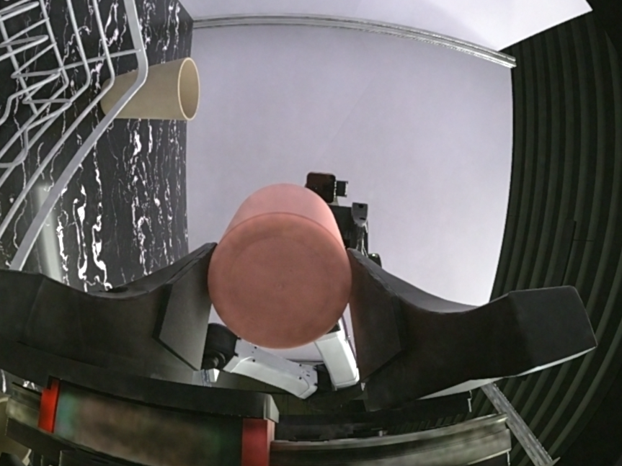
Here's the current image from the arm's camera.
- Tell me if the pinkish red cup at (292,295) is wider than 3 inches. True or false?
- False.
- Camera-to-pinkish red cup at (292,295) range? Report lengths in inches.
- 4.8 inches.
